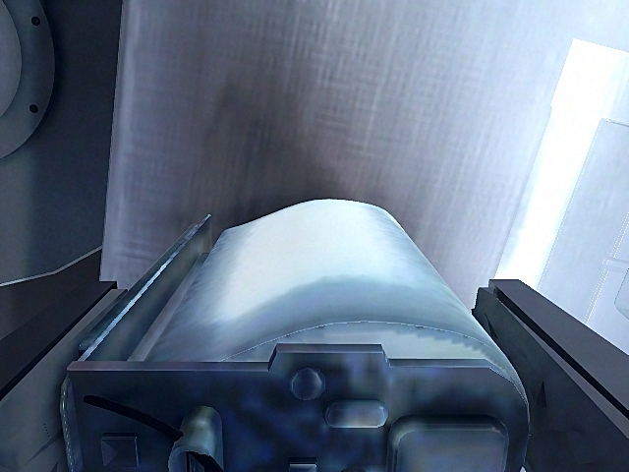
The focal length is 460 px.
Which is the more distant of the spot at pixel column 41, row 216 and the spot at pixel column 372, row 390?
the spot at pixel column 41, row 216
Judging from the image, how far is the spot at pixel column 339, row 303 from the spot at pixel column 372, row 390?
10 mm
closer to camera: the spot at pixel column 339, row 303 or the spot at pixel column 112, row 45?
the spot at pixel column 339, row 303
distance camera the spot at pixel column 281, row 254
73 mm
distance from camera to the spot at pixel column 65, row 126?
507 mm
